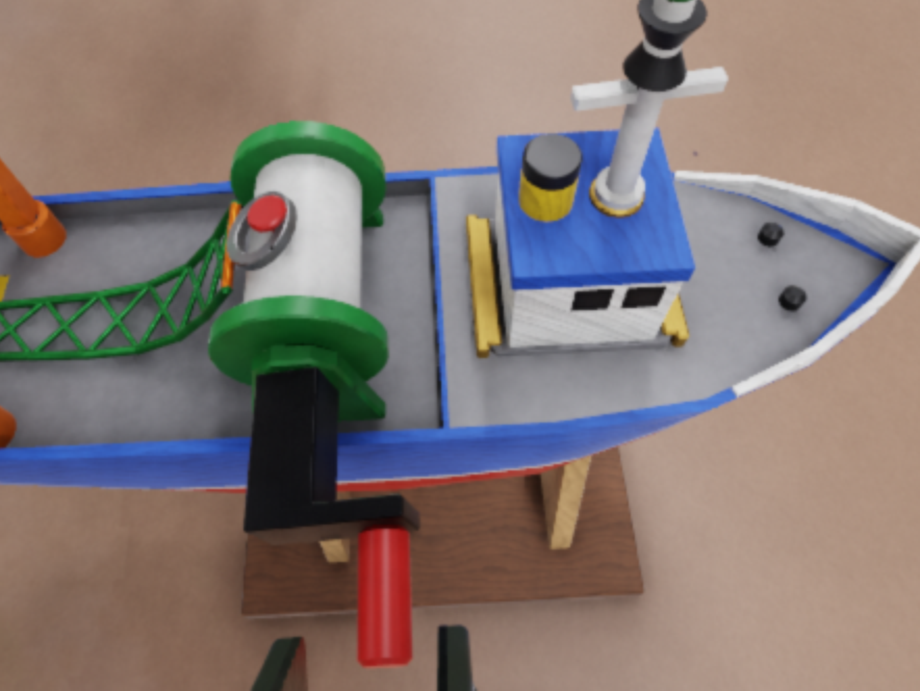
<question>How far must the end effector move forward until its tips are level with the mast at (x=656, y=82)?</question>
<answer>2.3 cm</answer>
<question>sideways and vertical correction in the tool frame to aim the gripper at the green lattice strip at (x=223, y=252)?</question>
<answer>6.0 cm left / 9.4 cm up</answer>
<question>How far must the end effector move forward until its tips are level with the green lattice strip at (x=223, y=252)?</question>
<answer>9.3 cm</answer>
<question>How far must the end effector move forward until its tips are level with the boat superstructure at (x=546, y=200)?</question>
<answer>6.0 cm</answer>
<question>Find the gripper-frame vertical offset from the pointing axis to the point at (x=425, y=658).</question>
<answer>11.9 cm down</answer>
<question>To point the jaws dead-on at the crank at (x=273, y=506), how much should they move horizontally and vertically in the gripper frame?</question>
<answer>3.1 cm left / 2.3 cm up</answer>
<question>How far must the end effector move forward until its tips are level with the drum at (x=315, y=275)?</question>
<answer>7.1 cm</answer>
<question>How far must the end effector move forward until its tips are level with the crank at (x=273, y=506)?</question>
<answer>4.3 cm</answer>
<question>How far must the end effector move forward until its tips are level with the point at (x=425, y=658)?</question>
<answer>23.8 cm</answer>
